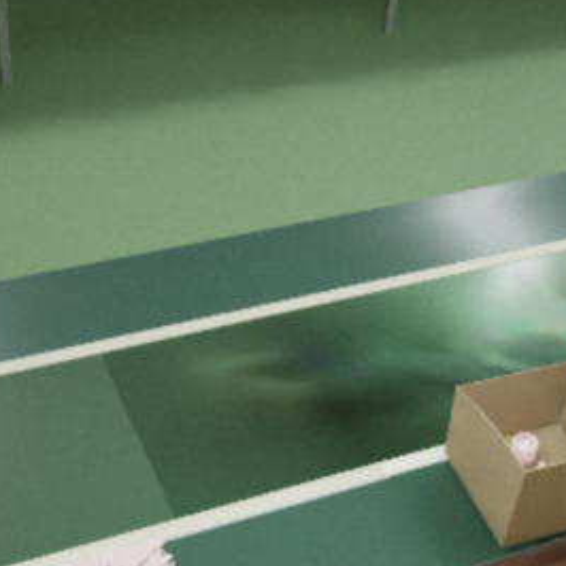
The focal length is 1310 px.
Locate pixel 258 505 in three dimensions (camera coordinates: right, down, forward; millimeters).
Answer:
(-55, 497, 2932)

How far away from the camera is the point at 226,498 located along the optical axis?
9.659ft

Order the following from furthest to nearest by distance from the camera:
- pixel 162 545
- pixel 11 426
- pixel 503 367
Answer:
pixel 503 367 > pixel 11 426 > pixel 162 545

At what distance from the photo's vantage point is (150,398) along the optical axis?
316.7 cm

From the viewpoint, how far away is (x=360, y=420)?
10.366 ft

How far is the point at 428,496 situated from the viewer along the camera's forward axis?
2983 mm

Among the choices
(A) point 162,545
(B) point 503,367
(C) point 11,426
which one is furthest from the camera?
(B) point 503,367

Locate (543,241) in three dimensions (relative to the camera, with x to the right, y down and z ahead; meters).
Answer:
(0.752, -0.121, 3.755)

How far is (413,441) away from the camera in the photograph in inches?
122.73

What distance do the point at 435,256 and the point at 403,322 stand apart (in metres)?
0.303

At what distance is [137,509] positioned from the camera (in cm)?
290.5

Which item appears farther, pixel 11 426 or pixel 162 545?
pixel 11 426

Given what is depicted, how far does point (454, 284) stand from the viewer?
3.582 m

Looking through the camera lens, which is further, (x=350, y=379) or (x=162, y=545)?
(x=350, y=379)

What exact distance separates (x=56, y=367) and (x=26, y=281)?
32.7cm

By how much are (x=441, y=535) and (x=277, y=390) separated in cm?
57.1

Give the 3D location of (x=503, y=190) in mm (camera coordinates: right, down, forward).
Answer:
(664, -280, 3934)

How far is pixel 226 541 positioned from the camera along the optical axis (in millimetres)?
2848

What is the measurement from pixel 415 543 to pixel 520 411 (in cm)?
44.3

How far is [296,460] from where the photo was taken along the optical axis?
3.046 m

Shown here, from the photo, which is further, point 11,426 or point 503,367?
point 503,367

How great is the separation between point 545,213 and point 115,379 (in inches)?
55.87

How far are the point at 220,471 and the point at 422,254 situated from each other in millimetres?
992
